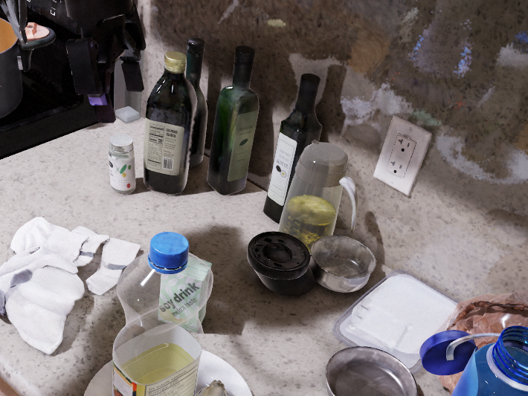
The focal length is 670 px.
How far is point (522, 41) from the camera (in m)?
0.871
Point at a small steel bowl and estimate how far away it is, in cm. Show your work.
Position in the image: (346, 270)
Edge pixels: (310, 248), (368, 277)
Size in the image = sqrt((368 - 310)^2 + (277 - 248)^2) = 65 px
Physical size: about 10.7 cm
Depth = focal length * physical size / size in the image = 670 * 10.7 / 65 = 110.3 cm
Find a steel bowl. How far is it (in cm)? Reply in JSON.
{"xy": [375, 393], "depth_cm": 95.6}
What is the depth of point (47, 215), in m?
1.135
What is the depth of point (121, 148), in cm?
114.8
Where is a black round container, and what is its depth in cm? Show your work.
Position in the image: (281, 256)
Edge pixels: (273, 231), (286, 295)
Size in the image = sqrt((286 - 273)^2 + (295 - 231)^2) = 65 px
Physical size: about 11.2 cm
Depth = focal length * physical size / size in the image = 670 * 11.2 / 65 = 115.4 cm
